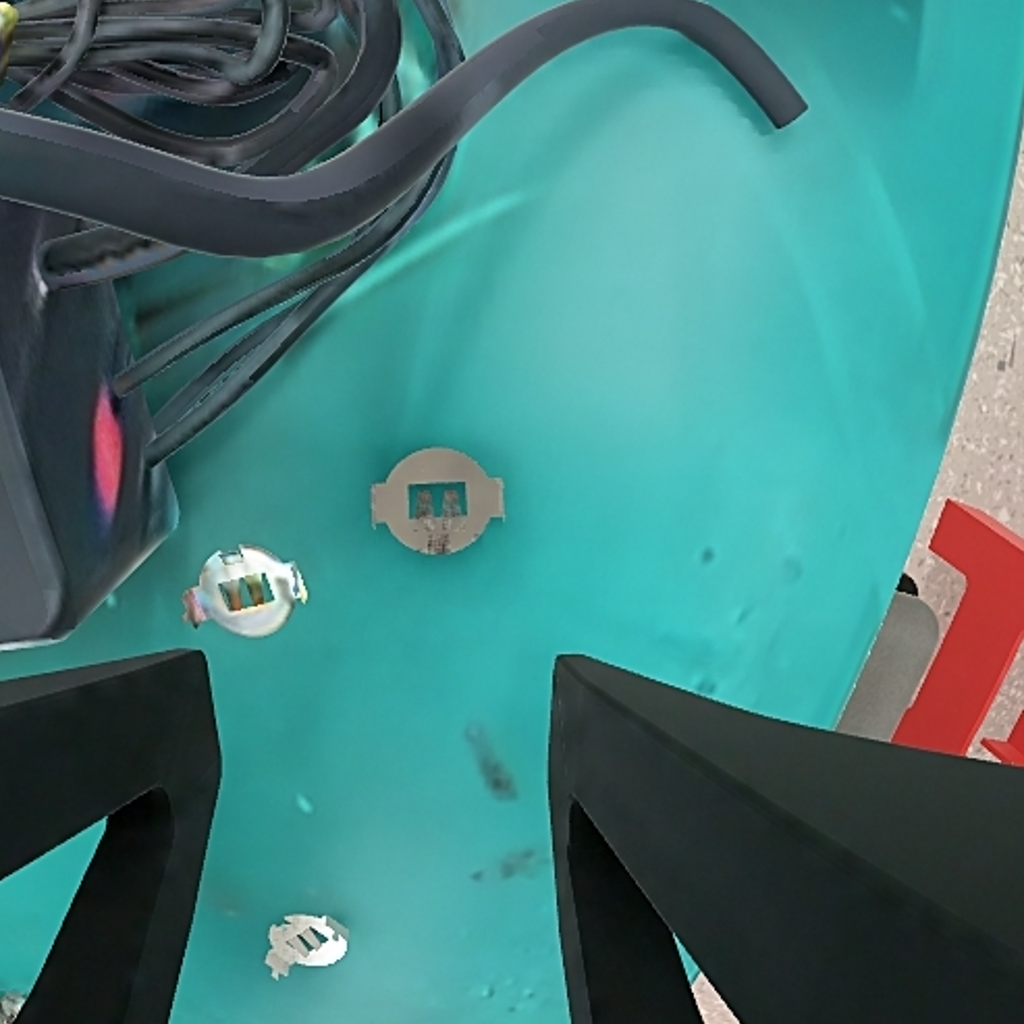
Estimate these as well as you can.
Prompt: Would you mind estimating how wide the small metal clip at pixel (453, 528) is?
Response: 2.1cm

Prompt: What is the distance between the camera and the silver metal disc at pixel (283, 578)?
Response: 13.8cm

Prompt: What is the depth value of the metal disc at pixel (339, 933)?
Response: 15.5cm

